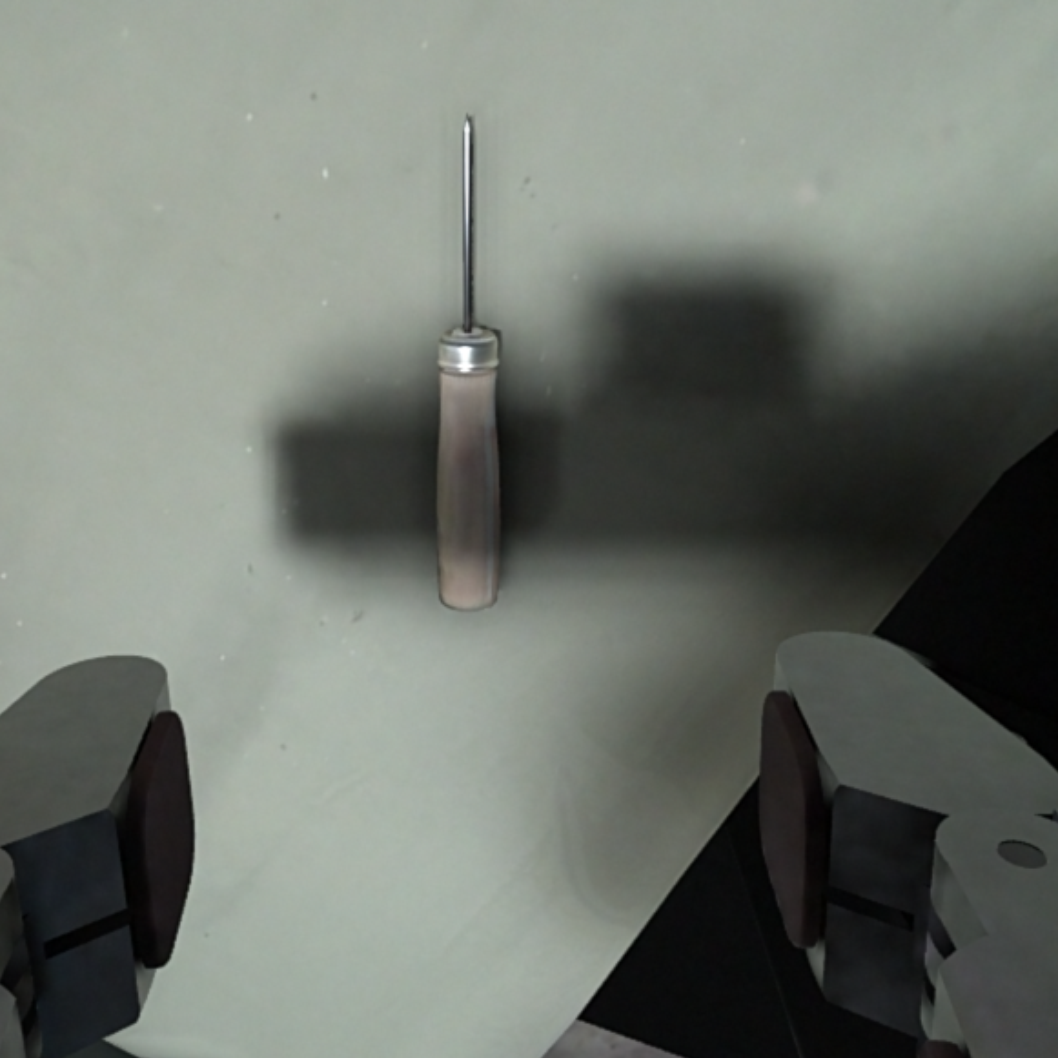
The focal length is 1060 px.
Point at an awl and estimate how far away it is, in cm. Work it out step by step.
Location: (463, 532)
Opposite edges: (468, 118), (468, 611)
Apparent size = 611 - 118 = 493 px
Physical size ~ 14.0 cm
Depth = focal length * physical size / apparent size = 1060 * 14.0 / 493 = 30.1 cm
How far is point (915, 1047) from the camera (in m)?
0.443
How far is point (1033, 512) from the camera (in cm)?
59.8
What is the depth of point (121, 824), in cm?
13.7
